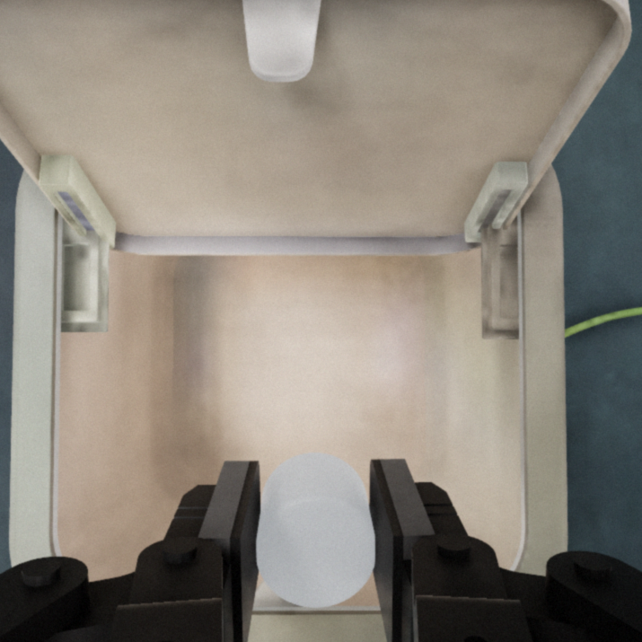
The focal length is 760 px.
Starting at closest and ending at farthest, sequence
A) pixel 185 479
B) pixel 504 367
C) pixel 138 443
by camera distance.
pixel 504 367 < pixel 138 443 < pixel 185 479

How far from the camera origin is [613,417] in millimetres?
348

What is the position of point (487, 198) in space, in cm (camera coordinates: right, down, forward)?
(3.9, -2.9, 18.0)

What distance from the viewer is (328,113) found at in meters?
0.151

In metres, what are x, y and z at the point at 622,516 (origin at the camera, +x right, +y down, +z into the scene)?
(0.137, 0.089, 0.346)

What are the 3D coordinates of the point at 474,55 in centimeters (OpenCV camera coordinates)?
(2.7, -4.7, 13.3)

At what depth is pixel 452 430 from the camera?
310 mm

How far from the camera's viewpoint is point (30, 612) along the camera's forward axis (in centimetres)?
9.5

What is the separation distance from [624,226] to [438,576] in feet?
0.951

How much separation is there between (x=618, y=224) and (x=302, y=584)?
26.8cm

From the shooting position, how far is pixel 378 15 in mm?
122

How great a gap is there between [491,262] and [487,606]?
0.122 metres

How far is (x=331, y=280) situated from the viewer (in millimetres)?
347

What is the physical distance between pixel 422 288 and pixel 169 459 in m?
0.136

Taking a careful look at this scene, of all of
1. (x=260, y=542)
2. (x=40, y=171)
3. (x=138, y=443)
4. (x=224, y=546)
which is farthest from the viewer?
(x=138, y=443)

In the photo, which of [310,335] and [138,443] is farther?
[310,335]

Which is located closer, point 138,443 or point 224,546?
point 224,546

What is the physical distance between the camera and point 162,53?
5.19 inches

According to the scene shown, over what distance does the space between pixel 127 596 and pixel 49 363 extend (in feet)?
0.300

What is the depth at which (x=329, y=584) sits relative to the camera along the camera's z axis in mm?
146

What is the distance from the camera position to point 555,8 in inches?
4.76

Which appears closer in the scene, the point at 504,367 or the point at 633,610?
the point at 633,610

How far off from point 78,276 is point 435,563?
13.0 centimetres
